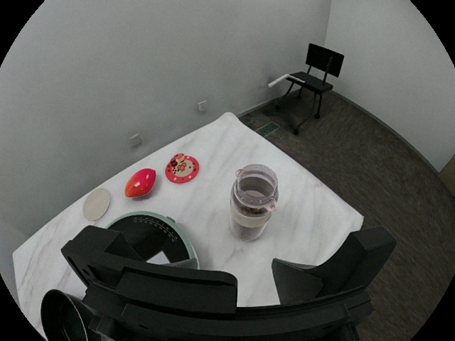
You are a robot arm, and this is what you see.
width check, the clear bottle vs 100 mm: is it wider
Answer yes or no. -> no
Which of the clear bottle and the red round coaster near x=180, y=173 is at the greater distance from the camera? Tell me briefly. -> The farther one is the red round coaster.
Measure the round coaster near x=97, y=199 to the red round coaster near x=180, y=173, straight line. Tell me briefly. -> Roughly 308 mm in a straight line.
